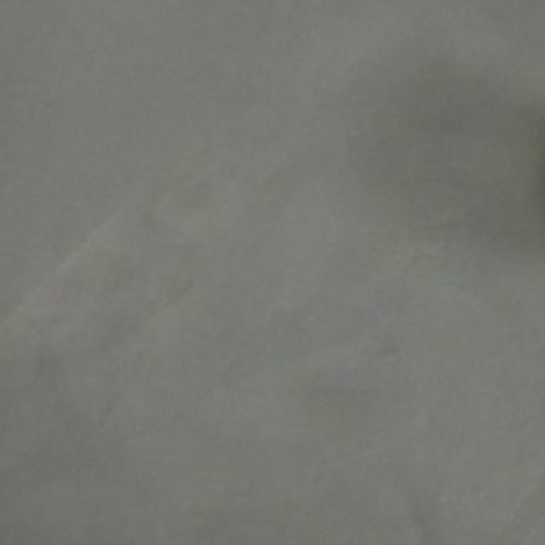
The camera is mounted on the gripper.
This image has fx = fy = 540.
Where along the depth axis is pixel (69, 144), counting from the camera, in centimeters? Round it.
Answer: 20
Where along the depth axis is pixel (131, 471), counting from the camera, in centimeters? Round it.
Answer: 17
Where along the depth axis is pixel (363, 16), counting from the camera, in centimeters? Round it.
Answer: 21
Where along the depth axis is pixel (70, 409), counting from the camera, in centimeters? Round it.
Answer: 17
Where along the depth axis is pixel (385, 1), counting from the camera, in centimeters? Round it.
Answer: 21
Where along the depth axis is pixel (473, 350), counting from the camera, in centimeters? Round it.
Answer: 17
